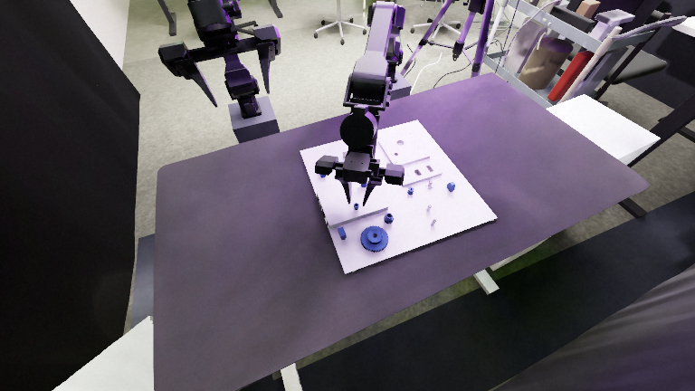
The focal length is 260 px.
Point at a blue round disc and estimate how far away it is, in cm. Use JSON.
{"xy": [375, 238], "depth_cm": 56.4}
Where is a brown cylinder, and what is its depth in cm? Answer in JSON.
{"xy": [550, 58], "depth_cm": 143.5}
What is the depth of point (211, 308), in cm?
51.0
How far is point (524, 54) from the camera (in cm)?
161.0
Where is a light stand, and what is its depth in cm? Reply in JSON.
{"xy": [475, 8], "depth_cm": 94.8}
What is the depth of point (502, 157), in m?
0.732
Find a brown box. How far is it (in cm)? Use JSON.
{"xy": [585, 10], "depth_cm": 124.6}
